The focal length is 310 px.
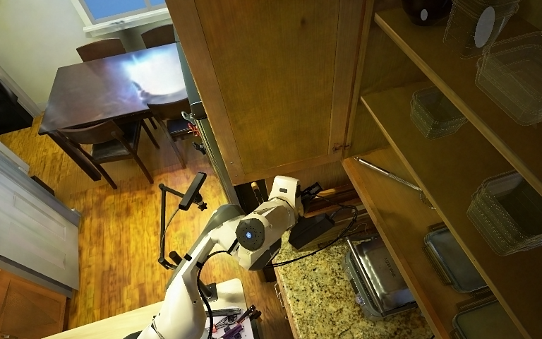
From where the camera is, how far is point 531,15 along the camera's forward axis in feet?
2.18

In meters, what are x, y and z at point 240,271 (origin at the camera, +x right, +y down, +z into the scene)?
(-0.235, 0.780, 2.406)

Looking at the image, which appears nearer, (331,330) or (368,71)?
(368,71)

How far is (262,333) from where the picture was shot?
2.14 metres

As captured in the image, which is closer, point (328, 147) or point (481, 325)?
point (481, 325)

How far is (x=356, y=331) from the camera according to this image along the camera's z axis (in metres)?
1.31

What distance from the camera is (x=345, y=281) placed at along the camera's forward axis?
143.0cm

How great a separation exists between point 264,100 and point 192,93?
276 millimetres

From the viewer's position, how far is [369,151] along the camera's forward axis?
3.964 feet

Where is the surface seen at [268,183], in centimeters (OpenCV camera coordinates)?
(-1.0, 5.6, 127.3)

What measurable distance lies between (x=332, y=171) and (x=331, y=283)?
1.690ft

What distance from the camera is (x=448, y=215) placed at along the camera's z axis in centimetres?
70.8

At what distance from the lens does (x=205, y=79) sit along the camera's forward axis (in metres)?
0.79

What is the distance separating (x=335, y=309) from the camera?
4.479ft

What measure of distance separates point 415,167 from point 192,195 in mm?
789

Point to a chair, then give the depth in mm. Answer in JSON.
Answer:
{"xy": [113, 133], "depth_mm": 2371}

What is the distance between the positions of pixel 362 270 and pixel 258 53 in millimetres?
929
